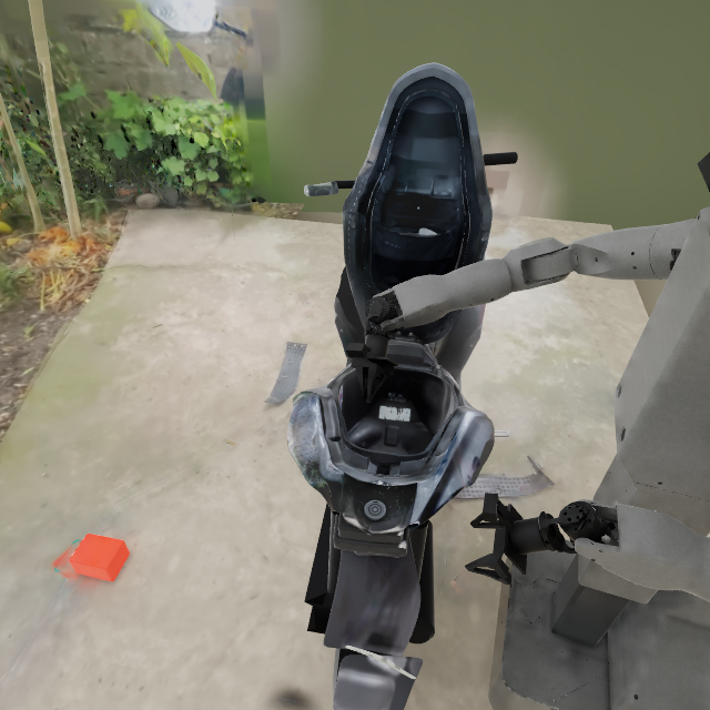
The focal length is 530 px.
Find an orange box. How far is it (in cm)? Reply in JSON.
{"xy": [92, 554], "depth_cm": 182.0}
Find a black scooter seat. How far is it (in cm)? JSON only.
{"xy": [395, 180], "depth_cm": 147.4}
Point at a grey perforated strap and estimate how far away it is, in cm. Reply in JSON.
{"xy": [288, 386], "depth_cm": 257.8}
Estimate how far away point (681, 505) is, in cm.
99.8
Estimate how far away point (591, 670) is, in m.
1.41
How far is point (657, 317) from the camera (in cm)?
93.0
